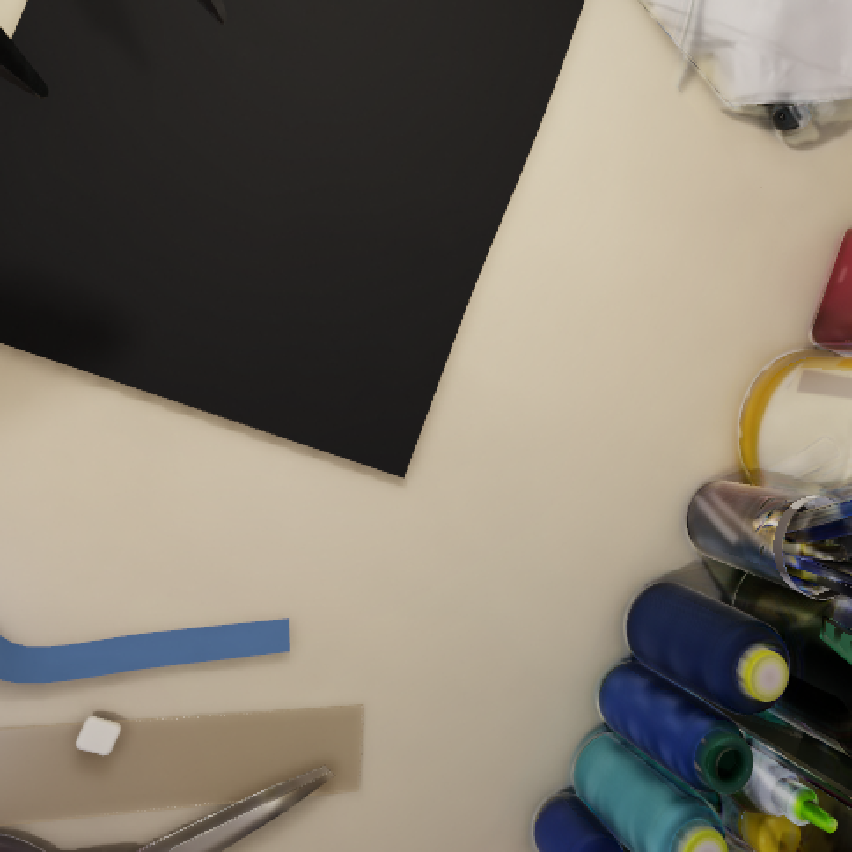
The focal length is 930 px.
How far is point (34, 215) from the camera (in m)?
0.474
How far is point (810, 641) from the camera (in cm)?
52.5
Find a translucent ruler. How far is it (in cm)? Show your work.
Location: (215, 743)
Edges: (148, 718), (155, 811)
Apparent size = √((155 - 148)² + (811 - 718)²) = 93 px
Actual size ≈ 4.7 cm
Distance = focal length × actual size / apparent size = 930 × 4.7 / 93 = 47.0 cm
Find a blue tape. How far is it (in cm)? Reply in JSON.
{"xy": [23, 664], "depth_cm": 46.1}
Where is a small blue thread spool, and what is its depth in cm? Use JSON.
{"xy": [588, 847], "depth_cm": 50.2}
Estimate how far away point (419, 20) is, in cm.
55.1
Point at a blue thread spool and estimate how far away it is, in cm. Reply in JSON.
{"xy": [713, 743], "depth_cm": 46.8}
